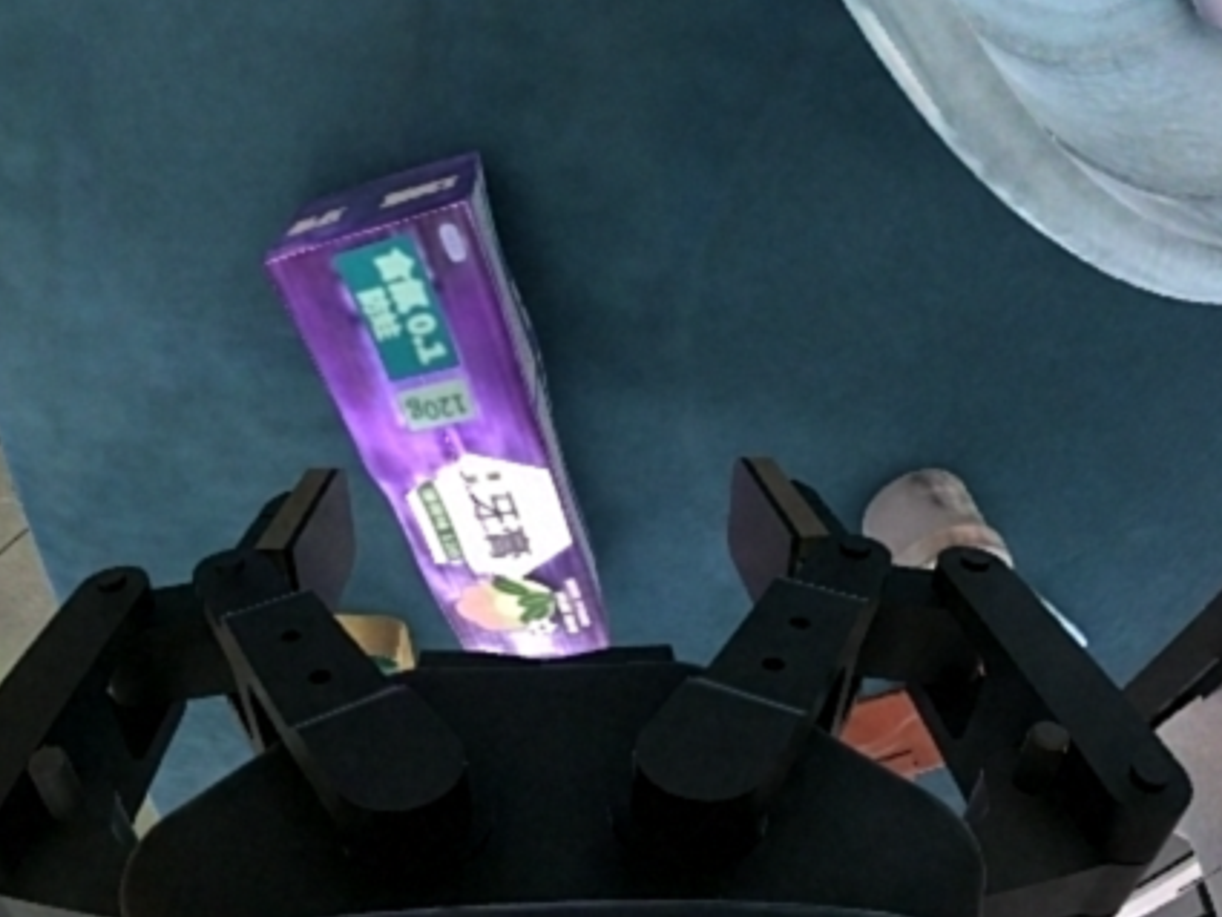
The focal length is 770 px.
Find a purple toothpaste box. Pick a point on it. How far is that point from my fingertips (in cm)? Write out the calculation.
Where the fingertips would meet: pixel (540, 499), depth ≈ 15.6 cm
Purple toothpaste box: pixel (478, 398), depth ≈ 21.0 cm
Ahead = object depth - fingertip depth = 21.0 - 15.6 = 5.4 cm
Right of the fingertips ≈ -1.7 cm
Down from the fingertips ≈ -2.5 cm
Straight-line distance = √(ahead² + right² + down²) = √(5.4² + (-1.7)² + (-2.5)²) = 6.2 cm
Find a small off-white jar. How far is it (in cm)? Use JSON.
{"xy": [910, 501], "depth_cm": 27.6}
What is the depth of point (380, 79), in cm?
18.8
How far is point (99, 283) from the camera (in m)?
0.225
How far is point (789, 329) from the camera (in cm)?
24.3
